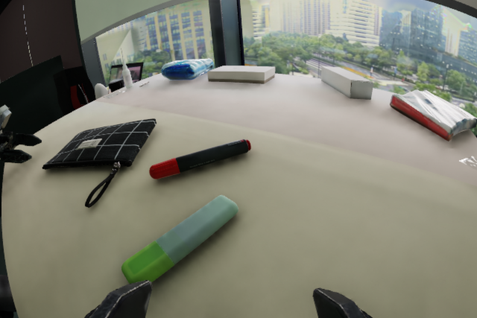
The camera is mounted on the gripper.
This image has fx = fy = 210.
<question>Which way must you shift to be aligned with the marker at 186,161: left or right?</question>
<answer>left</answer>
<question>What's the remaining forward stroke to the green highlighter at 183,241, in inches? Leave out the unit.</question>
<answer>2.3</answer>
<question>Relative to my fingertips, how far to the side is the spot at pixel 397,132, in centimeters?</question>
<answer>right: 27.0</answer>
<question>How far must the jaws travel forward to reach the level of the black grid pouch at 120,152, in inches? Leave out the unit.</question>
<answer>7.2</answer>
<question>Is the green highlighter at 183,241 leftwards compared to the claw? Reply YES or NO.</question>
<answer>YES</answer>
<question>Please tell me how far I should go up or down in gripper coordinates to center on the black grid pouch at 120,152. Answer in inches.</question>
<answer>up: 2.4</answer>
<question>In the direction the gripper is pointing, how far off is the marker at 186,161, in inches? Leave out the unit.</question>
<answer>5.9</answer>
